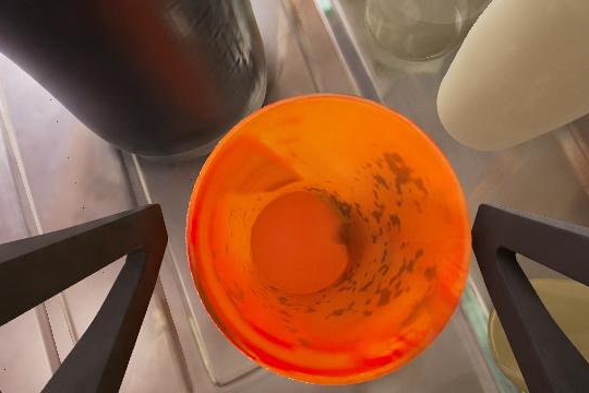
What left-right and up-down translation of the end effector aligns it with the orange cup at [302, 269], leaving depth alone in millimeters? Just the number. Positive means right and down.
-5, 78

find the forward offset of the point at [279, 7] from the fingertips along the gripper's axis
Measure in millimeters. Just the number.
177

Relative to my fingertips, how far to the side is the point at [279, 7] in millimeters? Just the number. Use signs: + is right.
-21

Hey, is the hand aimed at the point at [95, 26] to within about 39 mm? (yes/no)
no

